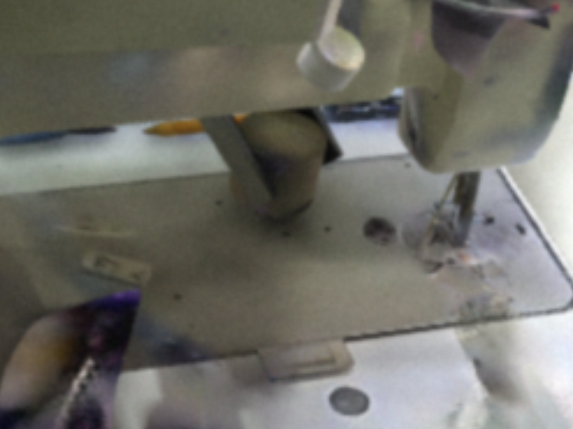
How far away does the spot at (70, 219) sit from the point where this was shot (meters)? No need to be exact. Answer: 1.4
How far away does the dark pouch located at (47, 416) sit from the point where this was shot (meters)? No need to be exact. Answer: 1.2
How far away does the spot at (550, 270) sit from the point where this was shot (meters)? No need to be exact. Answer: 1.4
How far away does the spot at (77, 344) sit from the point where this was shot (meters)? No need to be exact. Answer: 1.2
How far away does the spot at (244, 202) sit from the point where this was shot (meters)? No need to be exact. Answer: 1.4
How far away does the spot at (128, 344) sit from the point where this was shot (meters)? No need to be exact. Answer: 1.3
How far is the spot at (86, 284) from me, looking through this camera (meters)? No need to be exact. Answer: 1.3
Please tell me the depth of the spot at (63, 117) as seen from the camera. Use meters. No need to be exact. Answer: 1.2
